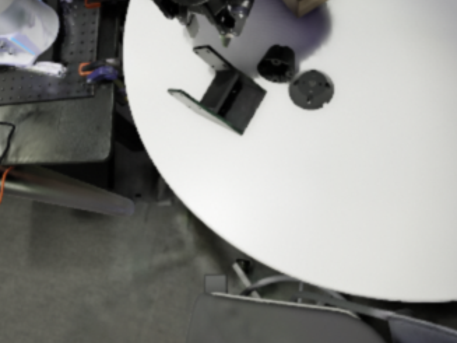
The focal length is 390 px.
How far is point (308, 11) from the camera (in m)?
0.685
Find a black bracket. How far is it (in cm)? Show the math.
Location: (235, 115)
Endpoints: (202, 116), (233, 67)
Span in the image = √((233 - 202)² + (116 - 67)²) = 58 px
Real span ≈ 9.5 cm
Depth = focal length · real span / span in the image = 390 · 9.5 / 58 = 63.9 cm
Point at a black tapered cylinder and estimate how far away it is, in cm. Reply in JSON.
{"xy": [277, 72], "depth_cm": 65.8}
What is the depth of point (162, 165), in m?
0.671
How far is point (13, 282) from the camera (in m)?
1.817
